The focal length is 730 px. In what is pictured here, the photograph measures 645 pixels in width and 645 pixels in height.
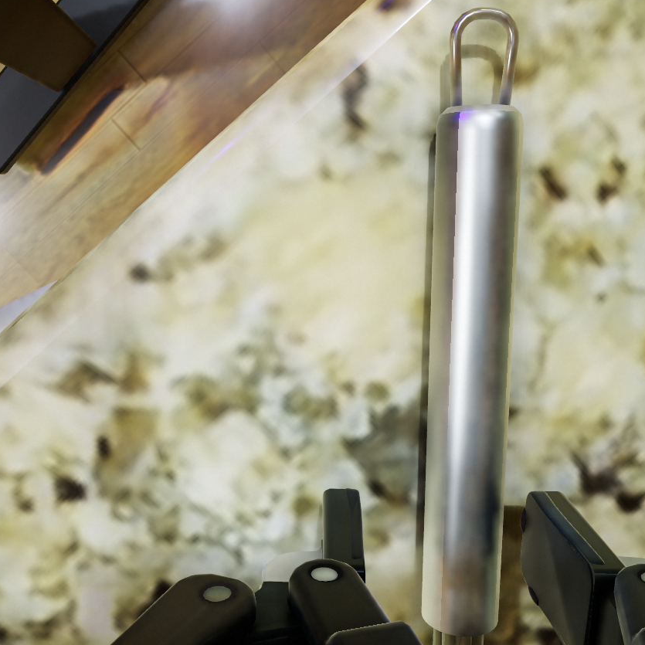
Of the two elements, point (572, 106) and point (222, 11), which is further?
point (222, 11)

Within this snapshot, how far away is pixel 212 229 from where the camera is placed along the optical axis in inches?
6.44

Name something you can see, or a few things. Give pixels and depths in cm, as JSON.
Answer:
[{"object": "silver handled utensil", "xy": [477, 448], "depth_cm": 15.8}]

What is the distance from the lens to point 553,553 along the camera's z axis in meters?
0.145

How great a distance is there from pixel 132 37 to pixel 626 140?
941 millimetres

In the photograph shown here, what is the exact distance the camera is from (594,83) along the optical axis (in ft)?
0.546

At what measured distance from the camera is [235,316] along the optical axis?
16.8cm

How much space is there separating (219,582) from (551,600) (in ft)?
0.238

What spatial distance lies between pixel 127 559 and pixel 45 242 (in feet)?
3.041

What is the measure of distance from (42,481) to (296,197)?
9.0 centimetres

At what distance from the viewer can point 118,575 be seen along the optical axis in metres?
0.176

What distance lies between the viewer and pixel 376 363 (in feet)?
0.568

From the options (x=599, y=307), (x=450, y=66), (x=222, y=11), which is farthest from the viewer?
(x=222, y=11)

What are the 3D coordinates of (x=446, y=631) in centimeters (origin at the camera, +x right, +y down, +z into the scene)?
(2.8, 7.1, 16.6)

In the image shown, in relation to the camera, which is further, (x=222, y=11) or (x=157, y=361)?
(x=222, y=11)

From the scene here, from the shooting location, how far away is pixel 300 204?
16.5 cm

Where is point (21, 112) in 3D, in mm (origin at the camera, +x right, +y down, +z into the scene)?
(-381, -265, 917)

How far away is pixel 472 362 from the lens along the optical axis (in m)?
0.155
